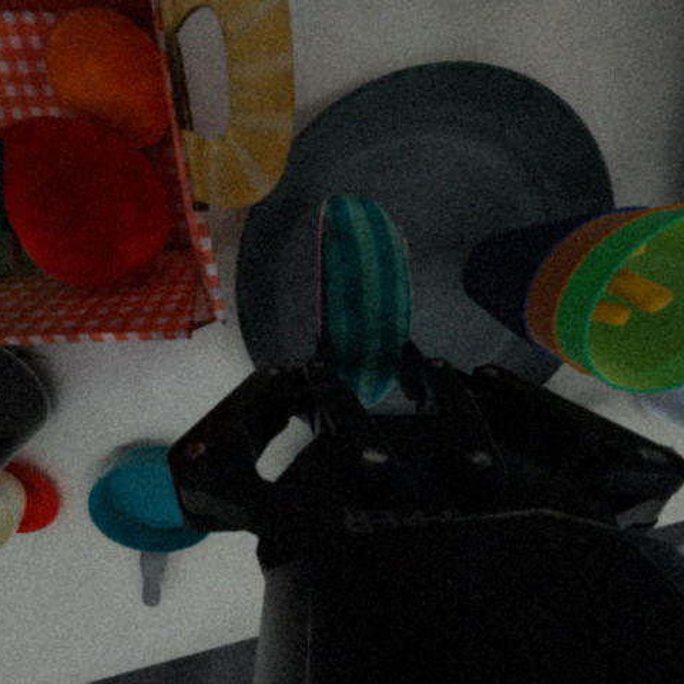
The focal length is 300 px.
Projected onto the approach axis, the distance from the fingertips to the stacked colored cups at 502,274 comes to 1.5 cm.
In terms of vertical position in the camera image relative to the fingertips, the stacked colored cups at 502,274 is further up.
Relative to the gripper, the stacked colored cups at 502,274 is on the right.
